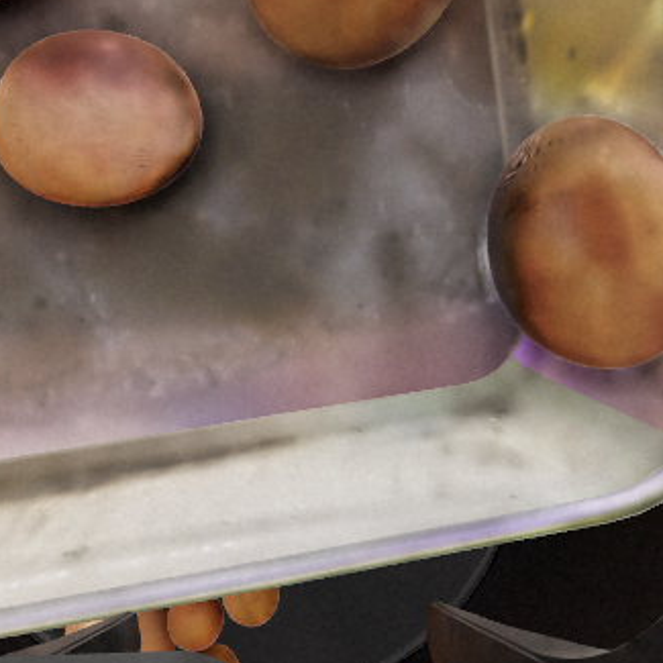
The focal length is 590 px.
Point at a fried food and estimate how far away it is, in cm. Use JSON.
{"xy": [52, 125], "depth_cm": 19.7}
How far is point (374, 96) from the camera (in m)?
0.230
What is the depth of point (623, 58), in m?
0.189
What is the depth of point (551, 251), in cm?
19.6
